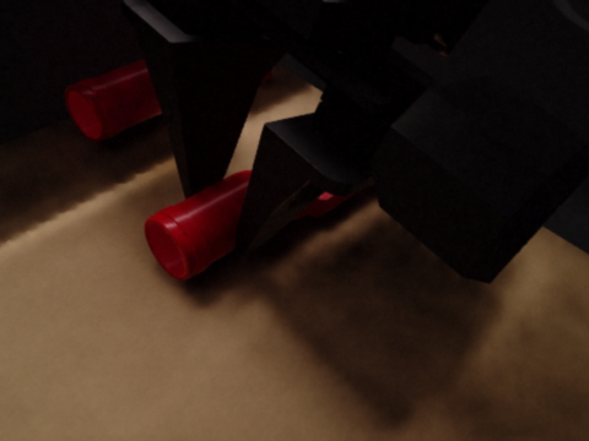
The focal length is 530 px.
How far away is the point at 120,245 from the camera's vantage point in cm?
21.0

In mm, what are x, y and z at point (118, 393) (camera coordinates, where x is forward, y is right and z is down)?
(170, -55, 54)

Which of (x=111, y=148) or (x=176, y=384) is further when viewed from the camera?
(x=111, y=148)

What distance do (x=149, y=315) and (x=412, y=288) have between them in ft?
0.34

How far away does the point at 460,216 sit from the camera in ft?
0.38

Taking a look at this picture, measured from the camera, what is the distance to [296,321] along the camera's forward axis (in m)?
0.20

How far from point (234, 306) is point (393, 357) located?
0.200 feet

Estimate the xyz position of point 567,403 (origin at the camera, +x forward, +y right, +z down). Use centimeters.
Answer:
(18.8, 10.0, 6.7)

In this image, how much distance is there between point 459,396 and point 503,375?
0.02 meters

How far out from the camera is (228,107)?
0.19 metres

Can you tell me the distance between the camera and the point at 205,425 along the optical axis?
0.17m

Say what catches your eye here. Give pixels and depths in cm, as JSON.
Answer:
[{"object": "red plastic molding", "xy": [174, 235], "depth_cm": 18.5}]

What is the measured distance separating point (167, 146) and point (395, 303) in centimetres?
12.9

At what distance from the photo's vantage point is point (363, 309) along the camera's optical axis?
0.20 meters

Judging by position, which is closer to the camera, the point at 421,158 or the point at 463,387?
the point at 421,158

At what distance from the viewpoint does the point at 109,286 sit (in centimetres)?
19.7

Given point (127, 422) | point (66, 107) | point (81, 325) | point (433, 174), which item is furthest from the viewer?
point (66, 107)

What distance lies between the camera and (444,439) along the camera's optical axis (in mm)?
173
